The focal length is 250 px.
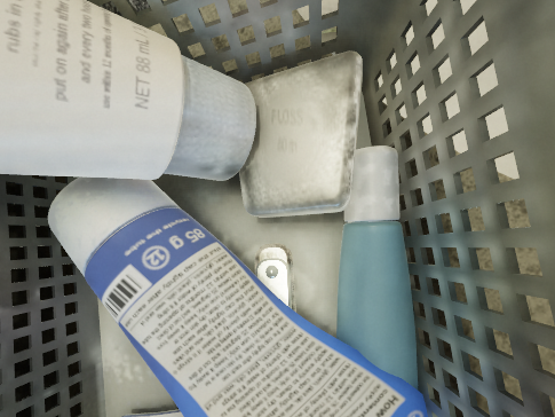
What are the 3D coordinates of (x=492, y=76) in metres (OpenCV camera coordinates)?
(0.173, -0.106, 0.235)

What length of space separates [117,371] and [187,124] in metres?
0.113

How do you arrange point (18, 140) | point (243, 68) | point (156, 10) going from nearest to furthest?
point (18, 140) < point (156, 10) < point (243, 68)

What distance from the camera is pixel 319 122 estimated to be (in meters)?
0.080

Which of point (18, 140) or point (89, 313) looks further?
point (89, 313)

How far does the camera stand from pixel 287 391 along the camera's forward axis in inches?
2.86

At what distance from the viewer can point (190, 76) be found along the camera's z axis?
66mm

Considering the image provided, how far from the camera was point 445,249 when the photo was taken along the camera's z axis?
67 mm

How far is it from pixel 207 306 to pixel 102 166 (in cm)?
4.8

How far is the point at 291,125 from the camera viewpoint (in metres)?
0.083

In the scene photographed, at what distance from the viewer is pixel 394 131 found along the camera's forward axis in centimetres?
8.3

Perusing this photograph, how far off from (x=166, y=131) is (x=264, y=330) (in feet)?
0.210

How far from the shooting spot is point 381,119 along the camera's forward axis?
90mm

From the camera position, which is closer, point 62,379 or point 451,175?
point 451,175

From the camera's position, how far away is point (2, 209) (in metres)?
0.081

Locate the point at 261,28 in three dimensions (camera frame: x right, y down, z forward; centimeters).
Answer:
(-0.6, -5.4, 8.0)

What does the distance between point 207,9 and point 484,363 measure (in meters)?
0.161

